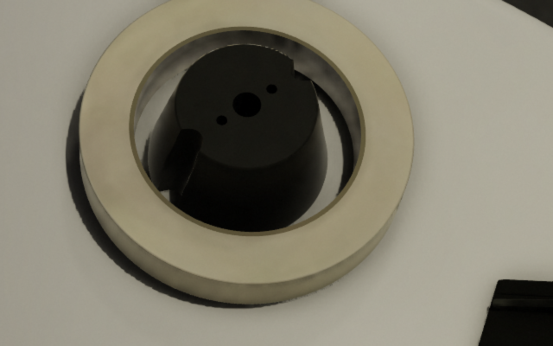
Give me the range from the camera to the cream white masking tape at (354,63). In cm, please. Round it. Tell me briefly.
Roughly 54 cm.
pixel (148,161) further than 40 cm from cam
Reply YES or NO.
YES
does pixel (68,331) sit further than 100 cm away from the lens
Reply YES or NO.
NO
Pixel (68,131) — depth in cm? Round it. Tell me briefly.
Maybe 54 cm.
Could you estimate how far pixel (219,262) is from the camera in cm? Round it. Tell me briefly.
That's 51 cm.
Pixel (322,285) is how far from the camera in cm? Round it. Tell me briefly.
Its depth is about 52 cm.
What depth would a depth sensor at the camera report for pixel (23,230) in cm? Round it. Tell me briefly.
The camera is 52 cm from pixel (23,230).
